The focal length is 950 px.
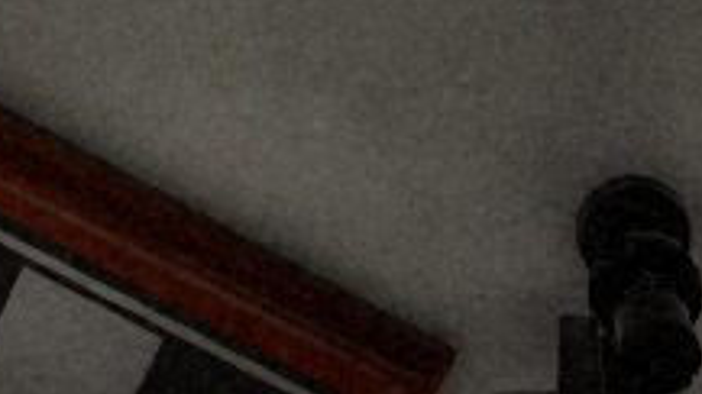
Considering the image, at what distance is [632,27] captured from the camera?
0.229 meters

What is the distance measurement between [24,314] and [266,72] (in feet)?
0.290

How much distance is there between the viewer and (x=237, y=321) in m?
0.251

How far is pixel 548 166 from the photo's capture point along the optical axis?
0.798 ft

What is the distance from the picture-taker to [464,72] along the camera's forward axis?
0.792 ft

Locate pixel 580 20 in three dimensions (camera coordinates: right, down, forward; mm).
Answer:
(58, -44, 232)

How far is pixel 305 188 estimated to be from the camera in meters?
0.258

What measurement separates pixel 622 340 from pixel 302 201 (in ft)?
0.364

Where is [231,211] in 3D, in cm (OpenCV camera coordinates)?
(-3.1, 0.4, 26.4)

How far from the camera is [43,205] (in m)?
0.253

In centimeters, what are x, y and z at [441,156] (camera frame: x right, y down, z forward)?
(2.4, -1.1, 24.8)

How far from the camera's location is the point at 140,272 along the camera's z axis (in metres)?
0.253

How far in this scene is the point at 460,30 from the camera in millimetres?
239

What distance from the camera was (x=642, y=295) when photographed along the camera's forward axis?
181 mm
